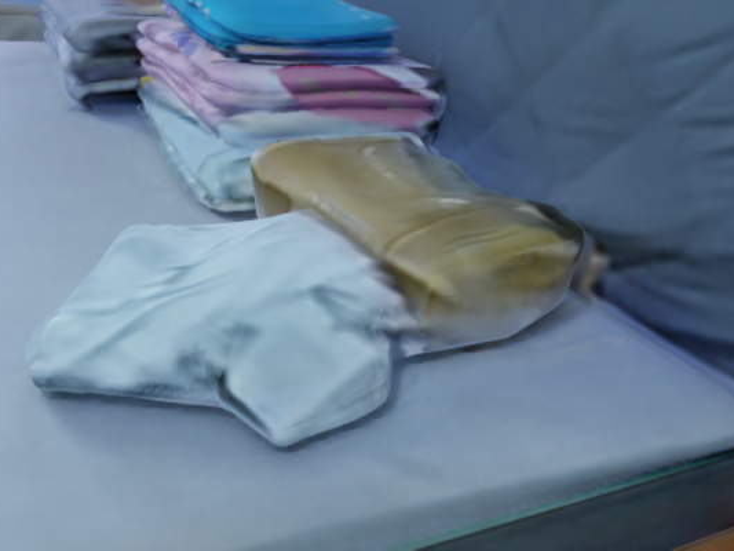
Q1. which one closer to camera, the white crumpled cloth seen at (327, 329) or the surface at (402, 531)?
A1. surface at (402, 531)

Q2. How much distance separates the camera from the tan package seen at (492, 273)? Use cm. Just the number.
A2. 63.3

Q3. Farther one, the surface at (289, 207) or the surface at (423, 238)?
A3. surface at (289, 207)

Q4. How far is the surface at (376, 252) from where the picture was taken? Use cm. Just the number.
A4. 65.9

